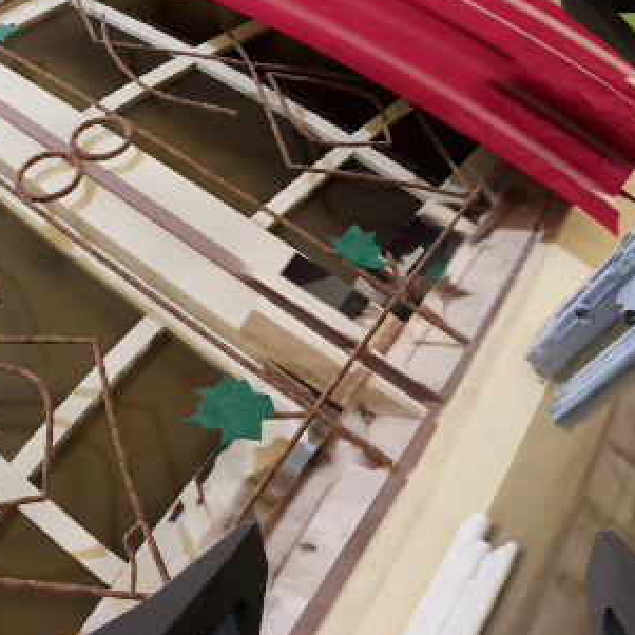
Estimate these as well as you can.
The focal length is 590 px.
The thick white tube at (475, 555) has a depth from the camera of 50.1 cm.
Pixel (617, 633) has a depth from the camera of 8.2 cm.
Pixel (536, 347) has a depth from the camera of 71.5 cm.
Pixel (304, 58) has a depth from the camera of 116.4 cm.
